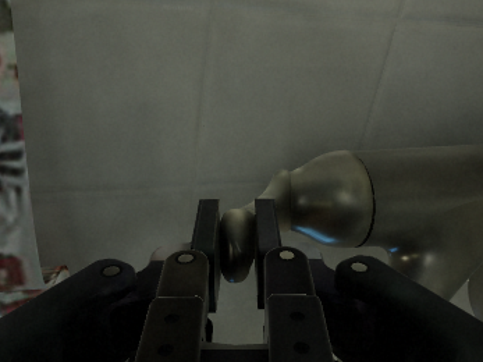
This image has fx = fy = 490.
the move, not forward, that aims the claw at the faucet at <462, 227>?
right by 115 mm; down by 37 mm
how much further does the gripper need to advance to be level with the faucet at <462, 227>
about 66 mm
